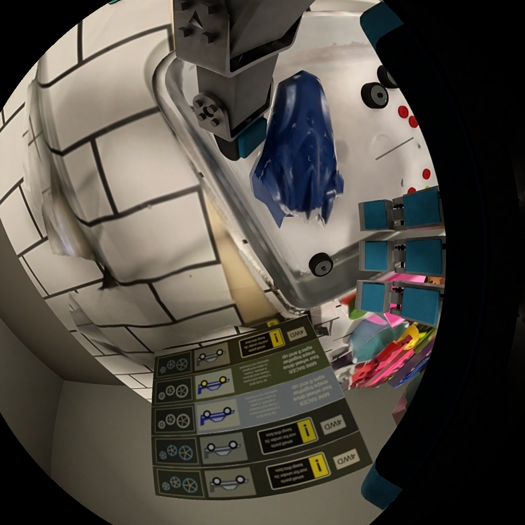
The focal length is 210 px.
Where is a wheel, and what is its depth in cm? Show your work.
Location: (317, 267)
Endpoints: (311, 271), (330, 257)
Span in pixels = √((330 − 311)² + (271 − 257)²) = 24 px
Real span ≈ 2.4 cm
Distance = focal length × real span / span in pixels = 210 × 2.4 / 24 = 21.0 cm
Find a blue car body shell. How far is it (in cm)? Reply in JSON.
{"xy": [309, 154], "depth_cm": 12.8}
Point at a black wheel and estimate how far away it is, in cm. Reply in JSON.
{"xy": [374, 95], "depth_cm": 11.2}
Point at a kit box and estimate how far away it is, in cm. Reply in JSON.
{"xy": [182, 479], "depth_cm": 12.0}
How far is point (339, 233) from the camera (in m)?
0.198
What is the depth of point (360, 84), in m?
0.114
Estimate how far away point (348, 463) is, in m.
0.115
